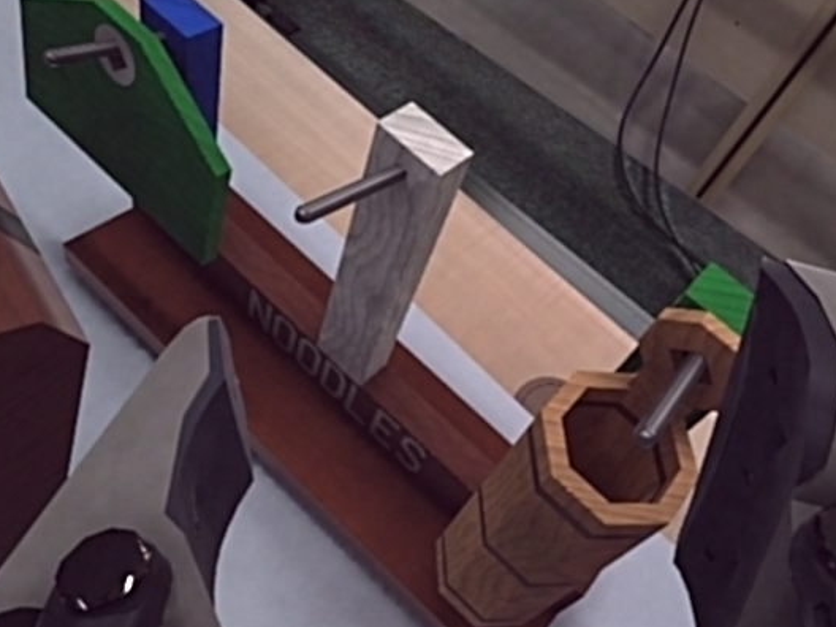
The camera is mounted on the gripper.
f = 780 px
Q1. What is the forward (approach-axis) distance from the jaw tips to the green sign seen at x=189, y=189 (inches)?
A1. Around 5.8 in to go.

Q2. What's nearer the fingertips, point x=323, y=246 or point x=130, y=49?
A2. That's point x=130, y=49.

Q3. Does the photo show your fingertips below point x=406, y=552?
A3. No.

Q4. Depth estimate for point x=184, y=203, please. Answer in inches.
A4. That's 11.2 in.

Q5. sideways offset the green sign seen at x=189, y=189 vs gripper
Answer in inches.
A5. Just about 4.1 in left.

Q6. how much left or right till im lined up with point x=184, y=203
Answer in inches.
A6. Roughly 4.3 in left.

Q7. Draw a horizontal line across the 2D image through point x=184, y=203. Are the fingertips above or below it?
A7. The fingertips appear below point x=184, y=203 in the 2D image.

